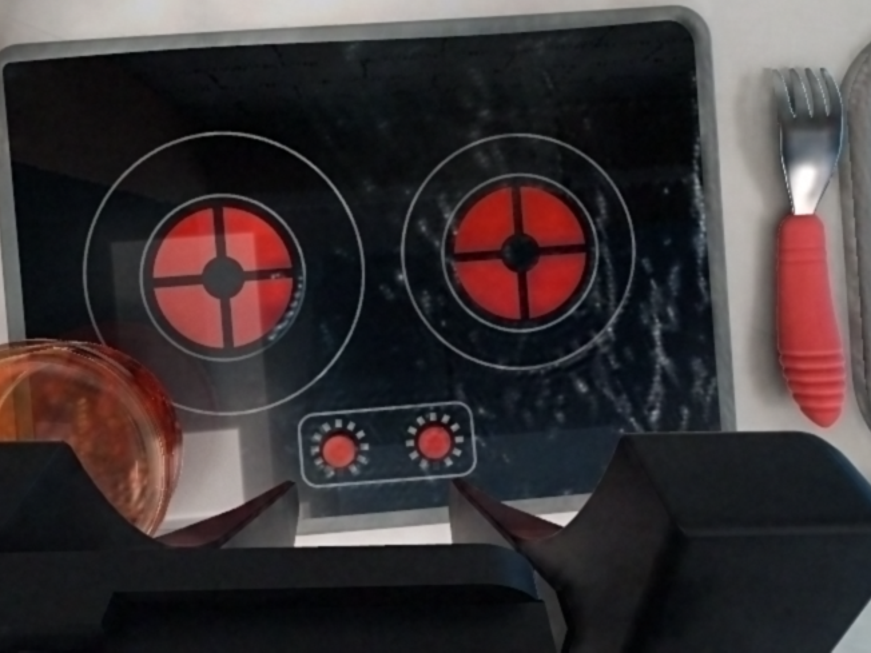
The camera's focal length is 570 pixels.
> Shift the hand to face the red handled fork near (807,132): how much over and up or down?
164 millimeters right, 68 millimeters up.
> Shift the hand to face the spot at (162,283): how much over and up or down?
81 millimeters left, 18 millimeters up.
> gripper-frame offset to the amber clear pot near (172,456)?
69 millimeters left, 19 millimeters down, 32 millimeters forward.
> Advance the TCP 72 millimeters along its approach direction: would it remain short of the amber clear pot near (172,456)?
No.
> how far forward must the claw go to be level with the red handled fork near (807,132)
102 millimeters.
